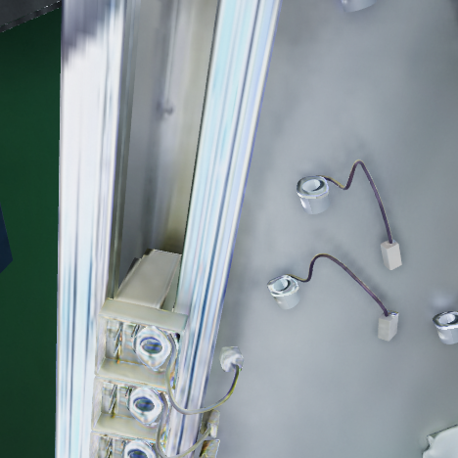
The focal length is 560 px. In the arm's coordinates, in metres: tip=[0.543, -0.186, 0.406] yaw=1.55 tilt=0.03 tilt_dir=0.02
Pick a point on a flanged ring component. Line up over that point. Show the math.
Flanged ring component: at (154, 342)
Spot straight below the gripper: (289, 15)
Offset right in the picture ≈ -0.082 m
Offset up in the picture ≈ -0.183 m
Picture right, in the arm's axes = (cos(yaw), sin(yaw)) = (cos(1.55), sin(1.55)) = (0.021, 1.000)
Picture up, in the arm's axes = (-sin(yaw), cos(yaw)) = (-1.000, 0.021)
Move = offset right · picture right + offset up · picture up = -0.082 · (0.021, 1.000) + (-0.183) · (-1.000, 0.021) = (0.181, -0.086) m
Goal = tip + move = (0.543, -0.186) + (0.181, -0.086) = (0.724, -0.272) m
Distance to move = √(0.181² + (-0.086)²) = 0.200 m
Already lined up (within 0.02 m)? 0.200 ≥ 0.02, so no
